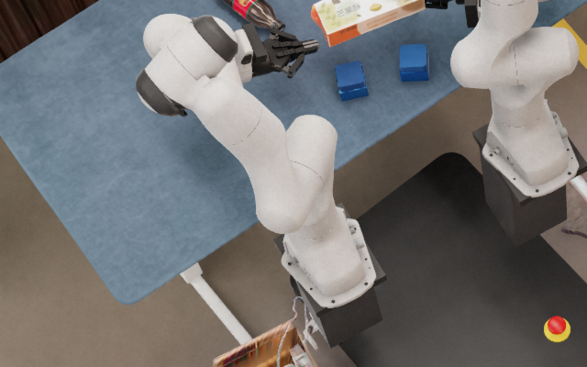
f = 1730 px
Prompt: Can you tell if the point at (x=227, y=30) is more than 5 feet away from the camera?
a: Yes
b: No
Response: a

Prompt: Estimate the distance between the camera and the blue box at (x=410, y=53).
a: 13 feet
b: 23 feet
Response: a

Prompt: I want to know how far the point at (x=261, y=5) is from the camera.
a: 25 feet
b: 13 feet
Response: b

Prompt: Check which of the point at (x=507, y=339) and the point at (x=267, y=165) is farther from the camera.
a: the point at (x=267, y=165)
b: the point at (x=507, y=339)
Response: b

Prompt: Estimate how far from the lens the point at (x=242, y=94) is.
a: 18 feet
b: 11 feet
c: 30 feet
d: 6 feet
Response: b

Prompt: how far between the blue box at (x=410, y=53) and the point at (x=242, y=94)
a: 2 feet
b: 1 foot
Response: a

